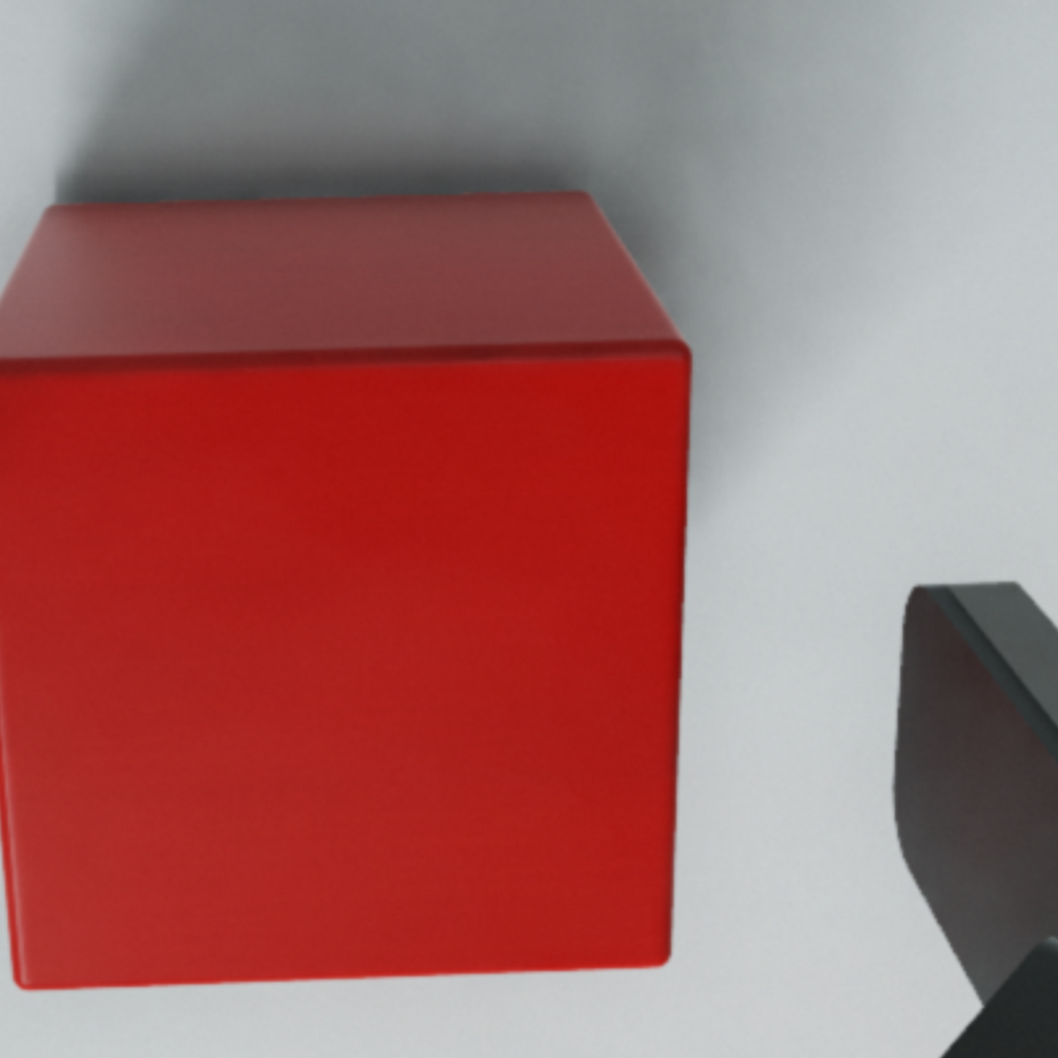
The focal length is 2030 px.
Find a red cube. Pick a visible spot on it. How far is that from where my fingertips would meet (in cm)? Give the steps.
Where the fingertips would meet: pixel (313, 691), depth ≈ 15.3 cm
Red cube: pixel (380, 690), depth ≈ 14.5 cm
Forward = object depth − fingertip depth = 14.5 − 15.3 = -0.8 cm
Right of the fingertips ≈ 0.5 cm
Down from the fingertips ≈ -0.1 cm
Straight-line distance = √(forward² + right² + down²) = √((-0.8)² + 0.5² + (-0.1)²) = 0.9 cm
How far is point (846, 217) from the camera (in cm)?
18.8
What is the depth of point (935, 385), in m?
0.194
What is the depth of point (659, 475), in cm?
14.1
